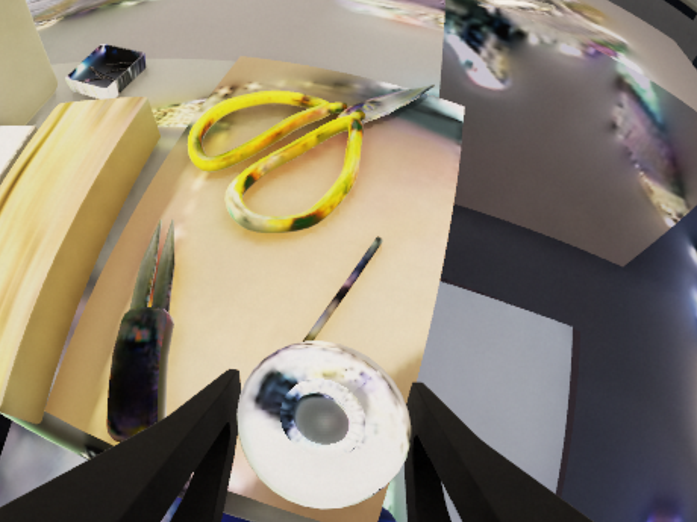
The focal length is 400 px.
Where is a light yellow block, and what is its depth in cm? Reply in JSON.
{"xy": [0, 321], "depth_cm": 13.6}
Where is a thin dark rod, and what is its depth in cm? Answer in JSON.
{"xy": [320, 324], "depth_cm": 16.9}
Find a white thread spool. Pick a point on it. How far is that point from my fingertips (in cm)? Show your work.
Where the fingertips would meet: at (324, 393), depth ≈ 10.9 cm
White thread spool: at (308, 433), depth ≈ 9.5 cm
Forward = object depth - fingertip depth = 9.5 - 10.9 = -1.4 cm
Right of the fingertips ≈ -0.4 cm
Down from the fingertips ≈ 0.8 cm
Total distance = √(forward² + right² + down²) = √((-1.4)² + (-0.4)² + 0.8²) = 1.7 cm
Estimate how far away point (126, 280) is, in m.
0.178
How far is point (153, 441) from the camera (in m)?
0.064
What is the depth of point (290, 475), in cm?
8.3
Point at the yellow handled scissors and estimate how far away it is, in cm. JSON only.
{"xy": [356, 118], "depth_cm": 20.7}
